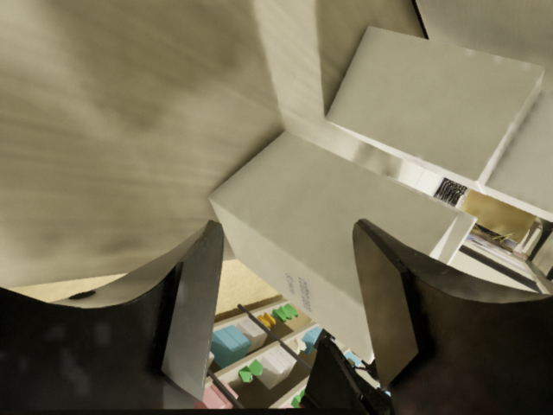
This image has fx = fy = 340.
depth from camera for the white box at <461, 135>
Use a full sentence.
The photo places the white box at <461, 135> at a depth of 26.6 cm.
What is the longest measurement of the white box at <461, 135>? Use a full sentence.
Judging from the image, the white box at <461, 135> is about 14.7 cm long.
